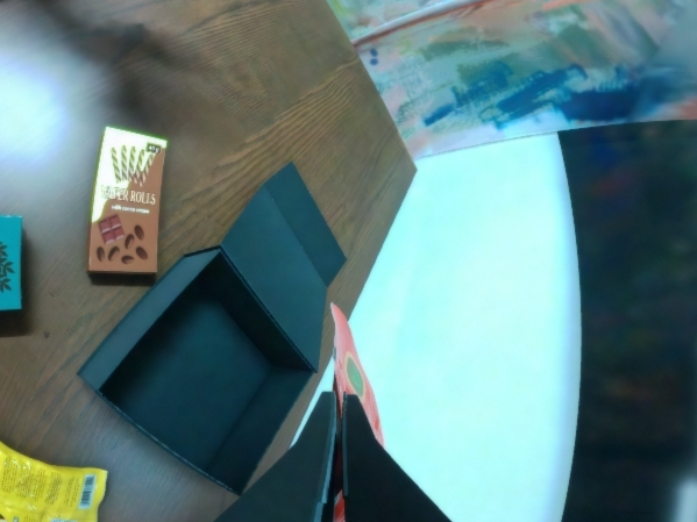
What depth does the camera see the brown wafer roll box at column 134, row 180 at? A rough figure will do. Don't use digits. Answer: twenty-nine centimetres
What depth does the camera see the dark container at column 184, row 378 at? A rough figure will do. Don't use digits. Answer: thirty-five centimetres
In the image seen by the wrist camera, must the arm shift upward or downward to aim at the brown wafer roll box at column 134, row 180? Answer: up
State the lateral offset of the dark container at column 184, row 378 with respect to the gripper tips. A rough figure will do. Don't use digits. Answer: left by nineteen centimetres
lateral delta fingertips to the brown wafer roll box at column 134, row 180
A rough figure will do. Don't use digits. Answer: left by twenty-two centimetres
